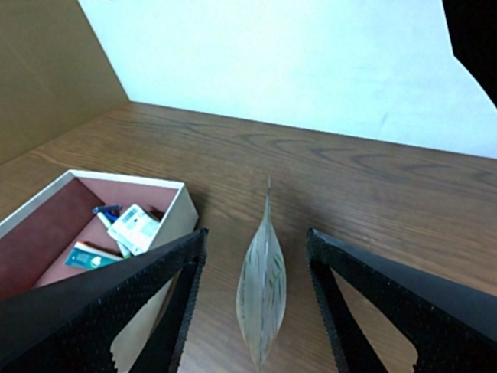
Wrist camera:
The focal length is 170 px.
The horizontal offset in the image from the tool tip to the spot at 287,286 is 4.8 centimetres right.
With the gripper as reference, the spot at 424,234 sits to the right.
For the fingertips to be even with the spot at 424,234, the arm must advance 16.3 centimetres.
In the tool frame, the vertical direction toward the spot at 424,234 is down.
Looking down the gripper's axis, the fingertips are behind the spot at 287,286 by 10.3 centimetres.
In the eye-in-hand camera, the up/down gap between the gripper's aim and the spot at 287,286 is 15.0 centimetres down.
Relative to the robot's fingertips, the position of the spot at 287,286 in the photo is lower.
